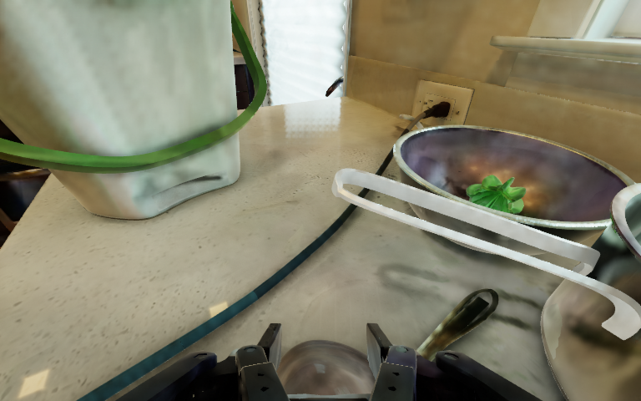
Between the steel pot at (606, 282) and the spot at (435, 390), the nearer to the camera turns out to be the spot at (435, 390).
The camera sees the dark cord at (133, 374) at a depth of 151 mm.
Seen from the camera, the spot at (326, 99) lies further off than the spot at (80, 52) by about 530 mm.
